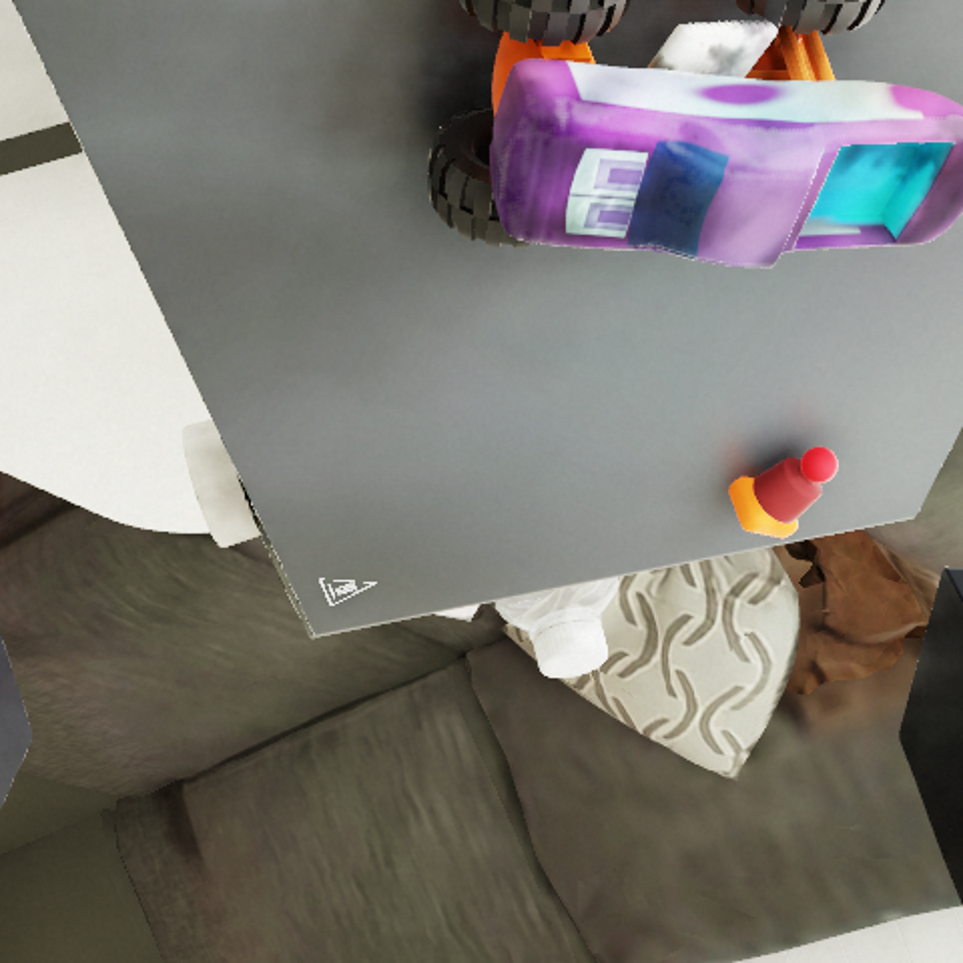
pixel column 923, row 57 lateral position vs fingertips ... Right 3 in
pixel column 626, row 390 side relative to gripper (left/right) ... Right
lens-to-pixel column 626, row 390 distance ... 10 in
